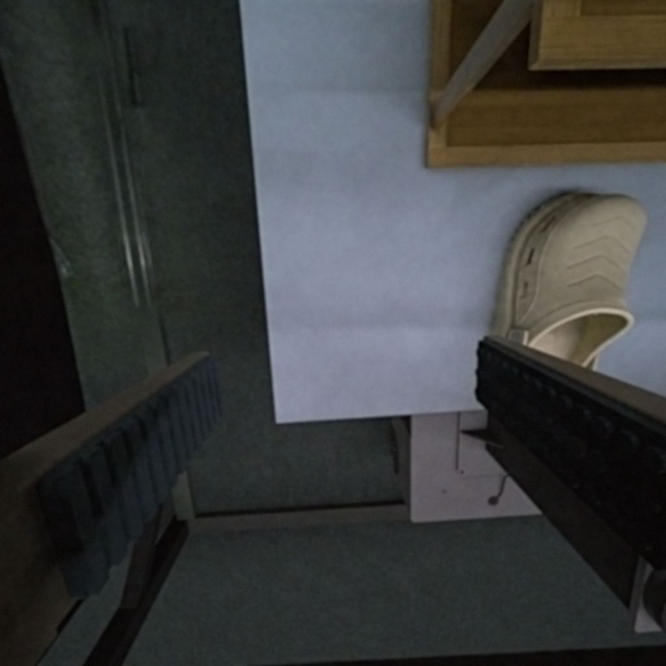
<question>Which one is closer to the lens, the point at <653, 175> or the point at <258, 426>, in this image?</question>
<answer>point at <653, 175></answer>
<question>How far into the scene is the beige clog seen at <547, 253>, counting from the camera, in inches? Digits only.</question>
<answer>12.8</answer>
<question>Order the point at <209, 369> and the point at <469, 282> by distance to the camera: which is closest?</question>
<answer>point at <209, 369></answer>
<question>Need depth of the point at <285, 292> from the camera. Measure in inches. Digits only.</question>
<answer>14.8</answer>
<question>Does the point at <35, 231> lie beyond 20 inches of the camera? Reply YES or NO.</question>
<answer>YES</answer>
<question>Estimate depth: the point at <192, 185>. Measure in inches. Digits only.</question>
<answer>36.6</answer>
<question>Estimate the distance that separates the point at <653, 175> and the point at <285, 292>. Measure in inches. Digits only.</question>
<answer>17.9</answer>
